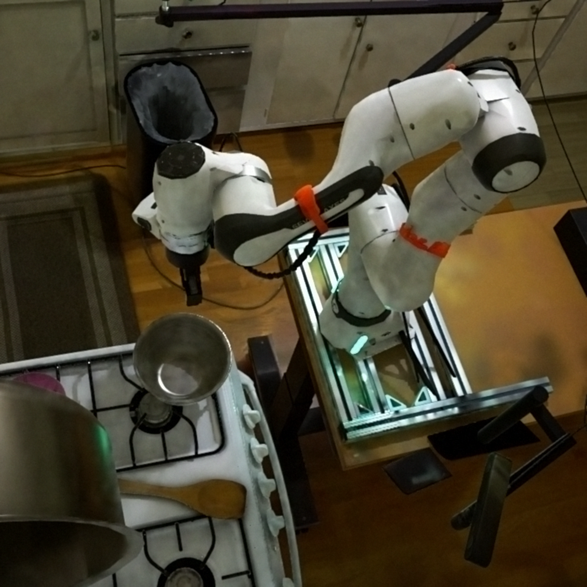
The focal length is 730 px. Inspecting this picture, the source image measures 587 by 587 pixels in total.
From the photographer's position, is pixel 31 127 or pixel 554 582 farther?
pixel 31 127

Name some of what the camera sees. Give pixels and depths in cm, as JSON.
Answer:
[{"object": "wooden spatula", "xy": [228, 494], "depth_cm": 133.0}, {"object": "cabinet door", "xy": [304, 72], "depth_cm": 267.4}, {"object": "burner grate", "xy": [189, 519], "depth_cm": 130.1}, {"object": "steel mixing bowl", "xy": [186, 365], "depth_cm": 140.7}]

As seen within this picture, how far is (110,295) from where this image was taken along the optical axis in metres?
2.48

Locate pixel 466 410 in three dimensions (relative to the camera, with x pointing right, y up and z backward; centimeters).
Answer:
(37.8, -25.6, -158.9)

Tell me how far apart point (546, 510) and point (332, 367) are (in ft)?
4.05

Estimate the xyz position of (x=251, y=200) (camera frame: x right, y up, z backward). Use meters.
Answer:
(-0.060, 0.133, -1.045)

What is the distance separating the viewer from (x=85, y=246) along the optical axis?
2555 millimetres

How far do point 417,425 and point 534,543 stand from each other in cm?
105.2

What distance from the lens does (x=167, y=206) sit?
107.0 centimetres

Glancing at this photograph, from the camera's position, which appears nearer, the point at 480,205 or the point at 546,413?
the point at 480,205

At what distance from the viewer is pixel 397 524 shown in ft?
7.52

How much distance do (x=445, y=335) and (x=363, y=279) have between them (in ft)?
1.15

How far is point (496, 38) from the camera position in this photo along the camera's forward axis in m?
2.78

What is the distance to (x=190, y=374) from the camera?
4.591 ft

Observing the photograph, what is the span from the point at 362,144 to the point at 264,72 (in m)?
1.72

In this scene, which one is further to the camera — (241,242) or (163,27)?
(163,27)

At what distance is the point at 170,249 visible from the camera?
116.1 centimetres

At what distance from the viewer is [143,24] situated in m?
2.25
